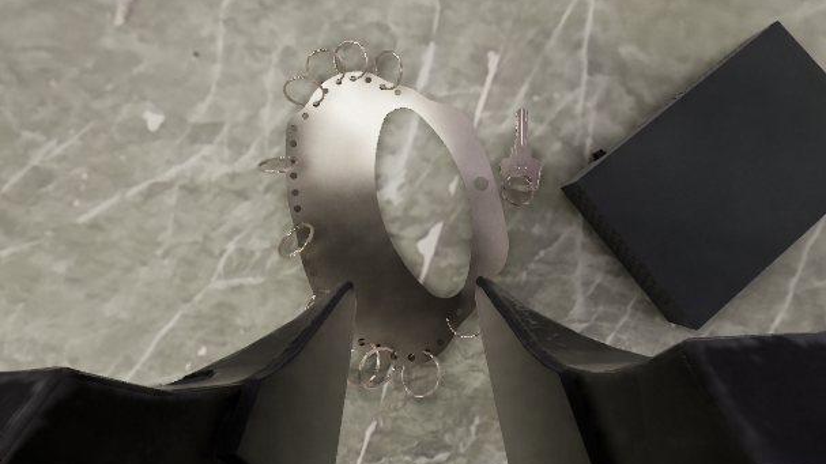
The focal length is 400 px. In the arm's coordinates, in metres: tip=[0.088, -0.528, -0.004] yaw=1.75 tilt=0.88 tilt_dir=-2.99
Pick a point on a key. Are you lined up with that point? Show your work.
Key: pixel (519, 165)
Where the gripper would land, going straight down: (415, 265)
Gap right in the picture ~ 0.065 m
Gap up in the picture ~ 0.055 m
Picture right, in the arm's axes = (cos(yaw), sin(yaw)) = (cos(1.75), sin(1.75)) = (-0.178, 0.984)
Picture up, in the arm's axes = (-sin(yaw), cos(yaw)) = (-0.984, -0.178)
Move = gap right * picture right + gap up * picture up = 0.065 * (-0.178, 0.984) + 0.055 * (-0.984, -0.178) = (-0.066, 0.054) m
Target = tip + move = (0.088, -0.528) + (-0.066, 0.054) = (0.022, -0.474) m
Length of the move = sqrt((-0.066)**2 + 0.054**2) = 0.085 m
Lined up (within 0.02 m)? 0.085 >= 0.02, so no
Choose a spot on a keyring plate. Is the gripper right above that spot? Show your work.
Keyring plate: pixel (385, 309)
Where the gripper would land, going straight down: (415, 265)
Gap right in the picture ~ -0.017 m
Gap up in the picture ~ -0.023 m
Picture right, in the arm's axes = (cos(yaw), sin(yaw)) = (cos(1.75), sin(1.75)) = (-0.178, 0.984)
Picture up, in the arm's axes = (-sin(yaw), cos(yaw)) = (-0.984, -0.178)
Move = gap right * picture right + gap up * picture up = -0.017 * (-0.178, 0.984) + (-0.023) * (-0.984, -0.178) = (0.026, -0.013) m
Target = tip + move = (0.088, -0.528) + (0.026, -0.013) = (0.114, -0.541) m
Length of the move = sqrt(0.026**2 + (-0.013)**2) = 0.029 m
Lined up (within 0.02 m)? 0.029 >= 0.02, so no
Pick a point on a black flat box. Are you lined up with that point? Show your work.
Black flat box: pixel (754, 165)
Where the gripper would land, going straight down: (415, 265)
Gap right in the picture ~ 0.190 m
Gap up in the picture ~ 0.044 m
Picture right, in the arm's axes = (cos(yaw), sin(yaw)) = (cos(1.75), sin(1.75)) = (-0.178, 0.984)
Picture up, in the arm's axes = (-sin(yaw), cos(yaw)) = (-0.984, -0.178)
Move = gap right * picture right + gap up * picture up = 0.190 * (-0.178, 0.984) + 0.044 * (-0.984, -0.178) = (-0.077, 0.179) m
Target = tip + move = (0.088, -0.528) + (-0.077, 0.179) = (0.011, -0.349) m
Length of the move = sqrt((-0.077)**2 + 0.179**2) = 0.195 m
Lined up (within 0.02 m)? 0.195 >= 0.02, so no
